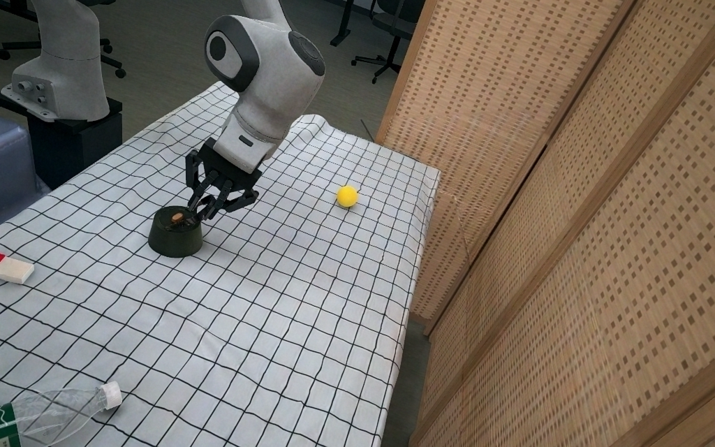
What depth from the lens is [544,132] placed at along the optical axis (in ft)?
4.455

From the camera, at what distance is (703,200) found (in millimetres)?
618

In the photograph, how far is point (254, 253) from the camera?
2.989ft

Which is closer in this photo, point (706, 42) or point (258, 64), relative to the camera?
point (258, 64)

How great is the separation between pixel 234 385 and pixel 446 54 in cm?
106.1

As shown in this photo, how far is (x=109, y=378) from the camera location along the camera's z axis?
63.7 centimetres

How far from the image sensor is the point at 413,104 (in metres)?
1.429

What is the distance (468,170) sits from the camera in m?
1.488

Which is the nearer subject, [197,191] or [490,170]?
[197,191]

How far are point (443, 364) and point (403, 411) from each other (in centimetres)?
23.0

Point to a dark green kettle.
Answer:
(193, 239)

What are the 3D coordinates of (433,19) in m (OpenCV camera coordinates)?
(0.213, -0.566, 1.290)

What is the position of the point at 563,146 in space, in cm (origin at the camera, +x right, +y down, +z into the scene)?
(55.4, -20.8, 124.9)

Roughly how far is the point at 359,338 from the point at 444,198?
0.851 metres

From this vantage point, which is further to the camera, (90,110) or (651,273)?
(90,110)

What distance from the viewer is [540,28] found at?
1227 mm

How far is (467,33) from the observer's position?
4.213 feet

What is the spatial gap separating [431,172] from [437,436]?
29.52 inches
